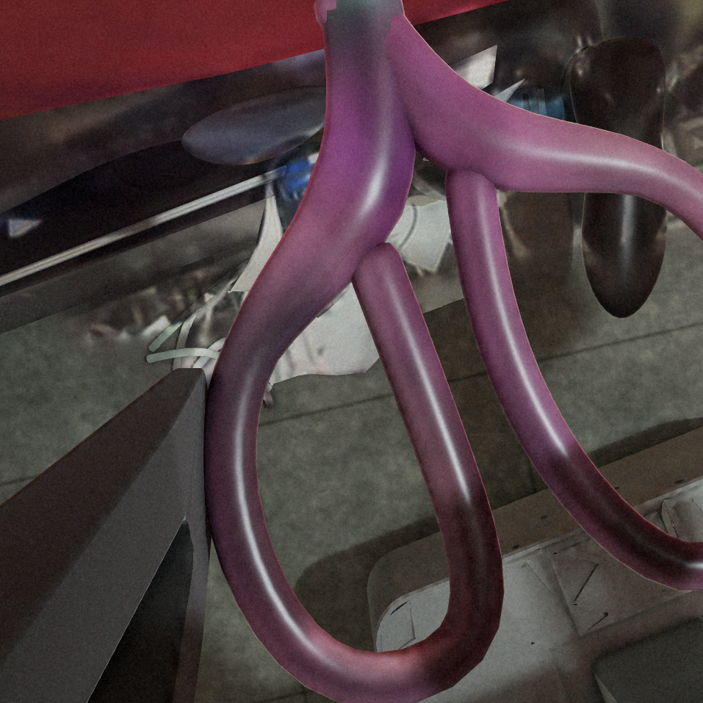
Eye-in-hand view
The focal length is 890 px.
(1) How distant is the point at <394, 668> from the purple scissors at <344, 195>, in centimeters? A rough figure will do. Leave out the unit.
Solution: 4
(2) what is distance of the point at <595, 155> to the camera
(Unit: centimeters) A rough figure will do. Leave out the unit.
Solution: 8
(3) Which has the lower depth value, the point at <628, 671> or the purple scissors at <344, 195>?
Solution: purple scissors at <344, 195>
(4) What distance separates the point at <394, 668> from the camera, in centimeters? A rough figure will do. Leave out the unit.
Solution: 8
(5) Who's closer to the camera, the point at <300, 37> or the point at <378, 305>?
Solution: point at <378, 305>
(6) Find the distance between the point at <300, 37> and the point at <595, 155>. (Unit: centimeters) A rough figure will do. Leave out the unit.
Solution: 20
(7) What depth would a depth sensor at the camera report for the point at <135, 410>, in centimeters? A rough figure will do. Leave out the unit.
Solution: 7
